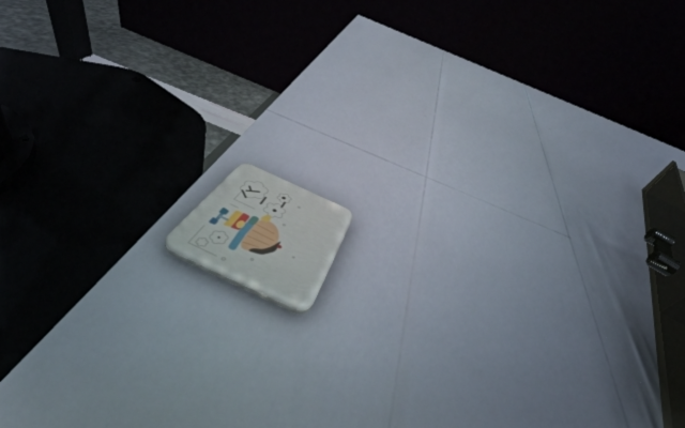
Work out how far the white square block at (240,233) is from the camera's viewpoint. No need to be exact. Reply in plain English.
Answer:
The photo places the white square block at (240,233) at a depth of 0.14 metres.
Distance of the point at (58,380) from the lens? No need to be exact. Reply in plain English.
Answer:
Along the camera's viewing axis, the point at (58,380) is 0.09 metres out.
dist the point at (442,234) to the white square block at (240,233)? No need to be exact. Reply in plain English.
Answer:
From the point at (442,234) to the white square block at (240,233) it is 0.10 metres.
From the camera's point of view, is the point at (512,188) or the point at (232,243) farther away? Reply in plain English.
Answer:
Of the point at (232,243) and the point at (512,188), the one sitting further away is the point at (512,188).
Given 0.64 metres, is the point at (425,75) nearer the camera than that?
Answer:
yes
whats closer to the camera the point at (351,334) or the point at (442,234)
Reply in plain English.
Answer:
Of the point at (351,334) and the point at (442,234), the lower depth value goes to the point at (351,334).
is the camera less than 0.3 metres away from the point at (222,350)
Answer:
yes
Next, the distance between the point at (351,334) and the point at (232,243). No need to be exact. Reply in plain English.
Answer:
distance from the point at (351,334) to the point at (232,243) is roughly 0.05 metres
